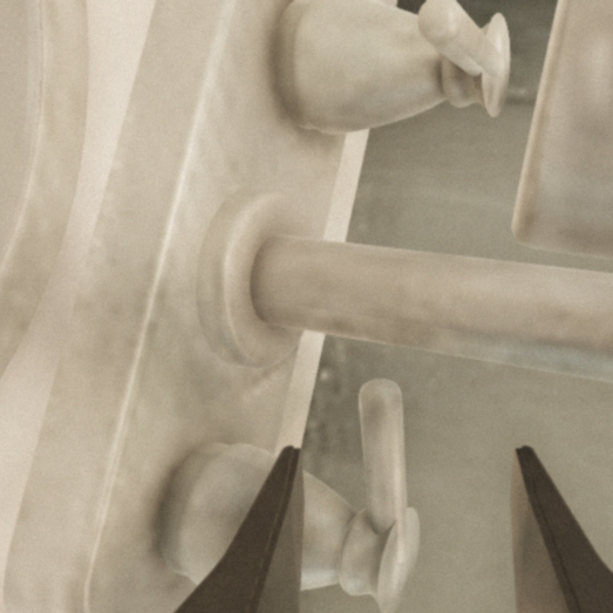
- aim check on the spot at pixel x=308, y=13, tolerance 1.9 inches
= no
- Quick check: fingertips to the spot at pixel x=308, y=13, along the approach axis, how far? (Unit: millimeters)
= 58
